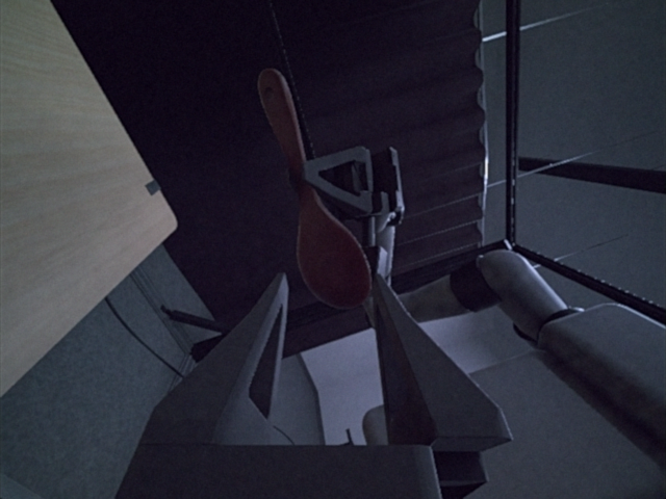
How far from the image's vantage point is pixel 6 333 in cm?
20.8

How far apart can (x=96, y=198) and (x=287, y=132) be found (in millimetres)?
304

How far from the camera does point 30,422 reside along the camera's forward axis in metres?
0.700

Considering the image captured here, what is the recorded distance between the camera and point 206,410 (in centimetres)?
6.6

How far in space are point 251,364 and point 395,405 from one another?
0.067 m

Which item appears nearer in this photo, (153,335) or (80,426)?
(80,426)

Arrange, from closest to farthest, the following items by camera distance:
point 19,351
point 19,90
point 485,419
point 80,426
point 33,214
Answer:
point 485,419, point 19,351, point 33,214, point 19,90, point 80,426

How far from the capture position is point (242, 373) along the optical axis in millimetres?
78

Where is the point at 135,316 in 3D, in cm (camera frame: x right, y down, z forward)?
(-88.5, 30.1, 117.6)

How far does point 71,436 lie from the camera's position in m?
0.781

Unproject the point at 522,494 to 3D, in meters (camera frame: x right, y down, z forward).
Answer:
(0.182, 0.235, 0.251)

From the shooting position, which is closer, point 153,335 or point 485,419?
point 485,419

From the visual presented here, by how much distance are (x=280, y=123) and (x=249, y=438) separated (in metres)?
0.206

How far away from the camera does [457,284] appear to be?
0.467 meters

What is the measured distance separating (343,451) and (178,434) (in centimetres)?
3.9

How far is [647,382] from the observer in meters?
0.278

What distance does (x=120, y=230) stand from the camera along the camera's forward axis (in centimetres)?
36.7

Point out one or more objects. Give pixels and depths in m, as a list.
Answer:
- brown wooden spoon (326, 264): 0.231 m
